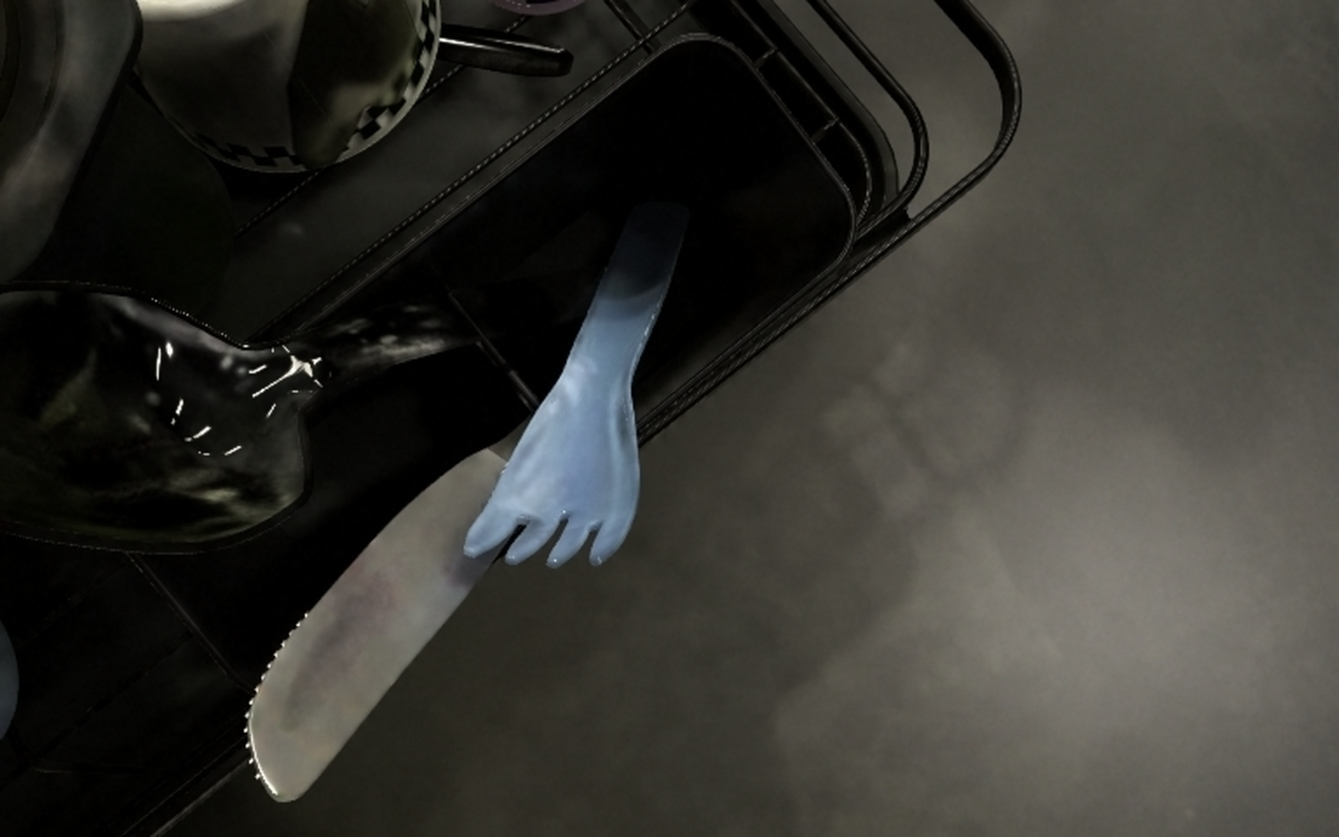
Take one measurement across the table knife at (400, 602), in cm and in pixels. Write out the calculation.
True size ≈ 1.8 cm
Endpoints: (352, 563), (437, 632)
Size in the image = sqrt((437 - 352)^2 + (632 - 563)^2) = 109 px
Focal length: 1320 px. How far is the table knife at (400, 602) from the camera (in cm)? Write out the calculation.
Distance = focal length * true size / size in the image = 1320 * 1.8 / 109 = 21.8 cm
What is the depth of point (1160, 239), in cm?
41.7
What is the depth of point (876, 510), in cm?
40.6
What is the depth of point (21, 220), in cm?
24.1
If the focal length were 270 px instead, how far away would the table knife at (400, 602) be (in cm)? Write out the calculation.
Distance = focal length * true size / size in the image = 270 * 1.8 / 109 = 4.5 cm
